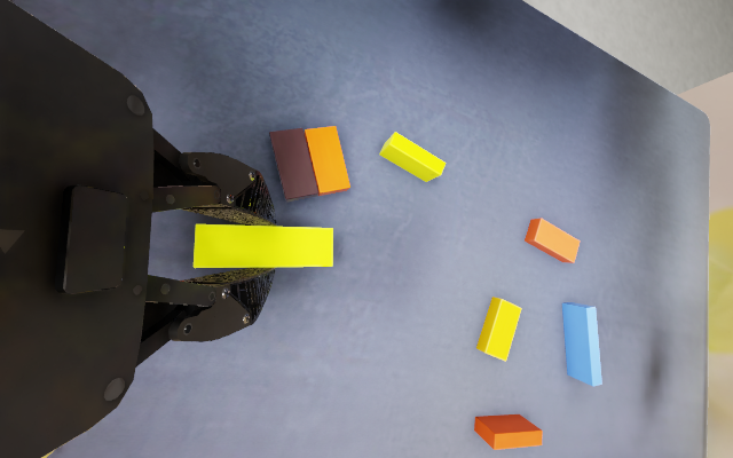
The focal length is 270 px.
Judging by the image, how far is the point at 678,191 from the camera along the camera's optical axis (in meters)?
0.40

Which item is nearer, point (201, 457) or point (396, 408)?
point (201, 457)

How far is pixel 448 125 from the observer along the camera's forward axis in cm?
29.4

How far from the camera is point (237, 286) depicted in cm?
13.4

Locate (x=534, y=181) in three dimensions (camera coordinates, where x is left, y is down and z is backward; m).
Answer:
(-0.201, -0.057, -0.323)

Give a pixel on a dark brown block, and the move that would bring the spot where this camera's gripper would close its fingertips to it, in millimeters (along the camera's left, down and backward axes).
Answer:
[300, 183], offset (-15, -52, -32)

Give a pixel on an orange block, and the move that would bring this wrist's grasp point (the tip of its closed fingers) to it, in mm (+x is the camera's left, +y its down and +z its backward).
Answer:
(332, 164), offset (-41, -70, -41)

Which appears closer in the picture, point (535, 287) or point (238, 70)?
point (238, 70)

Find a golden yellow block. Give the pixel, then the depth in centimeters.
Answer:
(489, 344), 27.2 centimeters

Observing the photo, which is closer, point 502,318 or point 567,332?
point 502,318

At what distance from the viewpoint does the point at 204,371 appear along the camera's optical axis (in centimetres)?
21.2

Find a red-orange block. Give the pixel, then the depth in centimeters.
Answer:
(545, 236), 30.3 centimeters

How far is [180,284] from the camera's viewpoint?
98 mm

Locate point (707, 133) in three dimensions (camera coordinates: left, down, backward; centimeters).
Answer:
(-54.7, -15.3, -43.3)

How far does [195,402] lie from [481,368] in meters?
0.27

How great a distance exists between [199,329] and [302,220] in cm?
14.3

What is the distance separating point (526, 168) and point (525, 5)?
0.21m

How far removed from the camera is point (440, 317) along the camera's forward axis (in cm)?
27.4

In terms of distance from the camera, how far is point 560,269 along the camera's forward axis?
0.33 meters

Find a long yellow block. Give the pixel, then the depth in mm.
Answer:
(246, 244), 182 mm

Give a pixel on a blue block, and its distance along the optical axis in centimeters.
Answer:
[575, 326], 30.6 centimeters

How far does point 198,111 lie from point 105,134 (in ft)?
0.66

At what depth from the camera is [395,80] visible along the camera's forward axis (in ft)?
0.92
